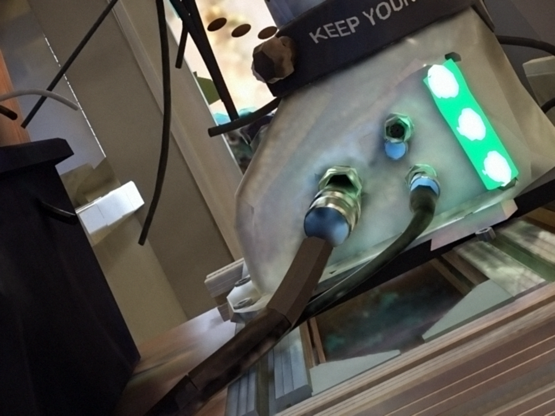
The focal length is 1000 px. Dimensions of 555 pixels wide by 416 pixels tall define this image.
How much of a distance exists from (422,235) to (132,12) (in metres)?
1.605

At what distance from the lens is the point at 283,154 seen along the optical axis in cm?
54.8

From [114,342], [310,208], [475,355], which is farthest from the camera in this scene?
[114,342]

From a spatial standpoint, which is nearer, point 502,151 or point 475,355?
point 475,355

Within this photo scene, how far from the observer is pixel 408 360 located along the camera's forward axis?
1.229 feet

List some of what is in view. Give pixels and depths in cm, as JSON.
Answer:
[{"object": "dark brown tube", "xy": [254, 345], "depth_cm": 44.3}]

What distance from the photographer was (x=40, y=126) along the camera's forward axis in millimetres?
2041

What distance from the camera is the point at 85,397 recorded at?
2.124 ft

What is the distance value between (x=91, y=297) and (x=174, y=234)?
1312 mm

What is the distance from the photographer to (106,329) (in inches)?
30.32

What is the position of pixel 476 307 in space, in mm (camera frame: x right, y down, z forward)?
(78, 39, 392)

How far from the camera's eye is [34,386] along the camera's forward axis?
22.36 inches

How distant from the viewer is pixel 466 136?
0.517 meters

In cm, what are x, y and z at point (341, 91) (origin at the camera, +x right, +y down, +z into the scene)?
(3.5, -6.3, 53.9)

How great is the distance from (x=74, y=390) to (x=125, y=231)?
1262 mm

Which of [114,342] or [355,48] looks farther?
[114,342]

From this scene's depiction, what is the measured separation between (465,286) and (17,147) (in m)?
0.335

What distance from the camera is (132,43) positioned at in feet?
6.646
